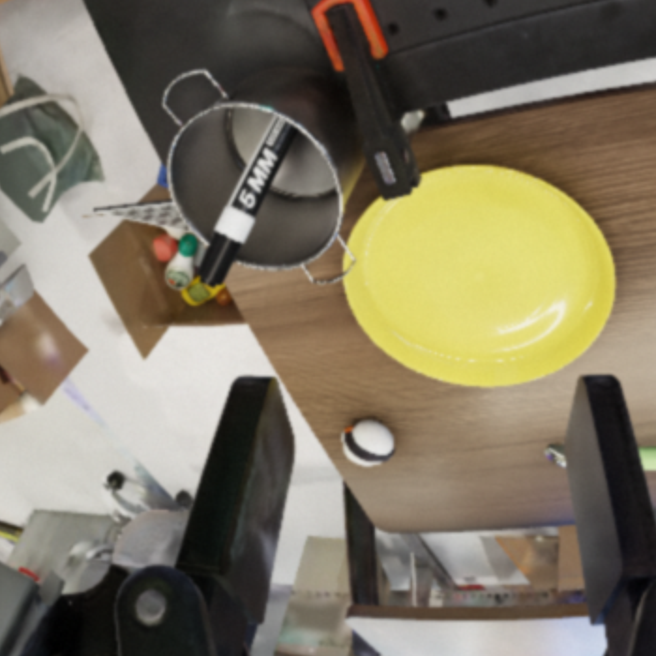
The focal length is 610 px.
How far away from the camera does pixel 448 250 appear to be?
397 mm

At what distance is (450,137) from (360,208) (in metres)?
0.081

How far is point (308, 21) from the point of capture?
297mm

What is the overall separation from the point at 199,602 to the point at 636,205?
1.176 feet

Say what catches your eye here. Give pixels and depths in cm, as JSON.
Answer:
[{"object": "yellow plate", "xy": [544, 282], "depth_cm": 39.2}]

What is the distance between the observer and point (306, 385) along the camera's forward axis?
535 millimetres

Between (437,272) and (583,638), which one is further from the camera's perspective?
(583,638)

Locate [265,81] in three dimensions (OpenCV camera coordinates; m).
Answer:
(-0.035, -0.123, 0.292)

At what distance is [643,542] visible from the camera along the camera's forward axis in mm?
68

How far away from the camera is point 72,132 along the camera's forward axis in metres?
1.275

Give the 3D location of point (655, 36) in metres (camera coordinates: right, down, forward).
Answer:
(0.157, -0.146, 0.245)

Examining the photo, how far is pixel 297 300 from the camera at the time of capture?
47.2 cm

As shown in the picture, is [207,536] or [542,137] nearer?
[207,536]

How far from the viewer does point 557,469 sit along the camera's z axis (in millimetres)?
528

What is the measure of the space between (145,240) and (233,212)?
3.252ft

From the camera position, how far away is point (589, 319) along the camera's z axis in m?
0.397

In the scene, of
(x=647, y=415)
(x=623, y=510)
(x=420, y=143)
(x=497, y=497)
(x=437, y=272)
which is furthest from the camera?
(x=497, y=497)
